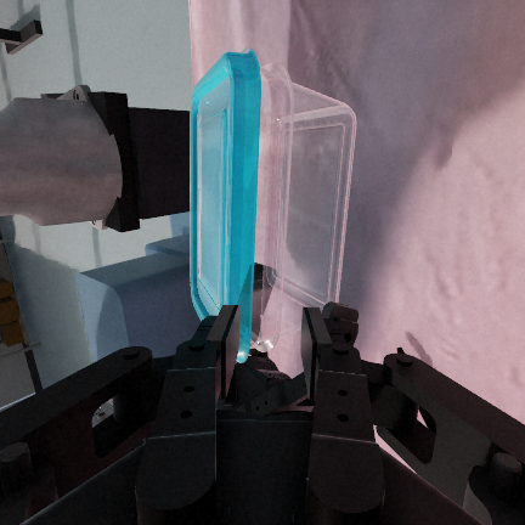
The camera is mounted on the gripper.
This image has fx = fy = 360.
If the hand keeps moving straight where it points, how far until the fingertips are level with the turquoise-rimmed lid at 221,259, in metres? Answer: 0.031 metres
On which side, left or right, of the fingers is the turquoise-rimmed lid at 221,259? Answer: Left
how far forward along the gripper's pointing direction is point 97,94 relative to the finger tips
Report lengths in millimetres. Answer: 331 millimetres
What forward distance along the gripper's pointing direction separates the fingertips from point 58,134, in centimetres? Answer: 29.6 centimetres
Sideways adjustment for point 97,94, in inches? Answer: Left: 8.3 inches
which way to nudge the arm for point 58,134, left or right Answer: Left
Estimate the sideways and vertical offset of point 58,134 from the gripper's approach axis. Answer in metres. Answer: Left: 0.243 metres, then up: 0.107 metres
